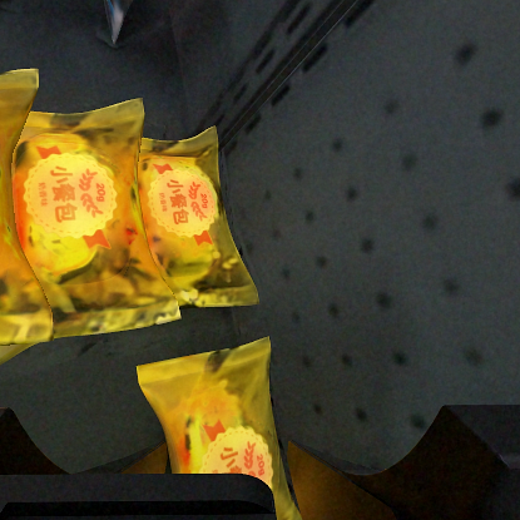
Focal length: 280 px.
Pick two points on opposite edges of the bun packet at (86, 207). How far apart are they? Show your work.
Physical size ≈ 11.9 cm
Endpoints: (70, 114), (109, 332)
Size in the image = √((109 - 70)² + (332 - 114)²) = 221 px
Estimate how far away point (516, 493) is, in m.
0.038
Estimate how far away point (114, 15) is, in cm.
20.0
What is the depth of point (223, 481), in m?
0.033
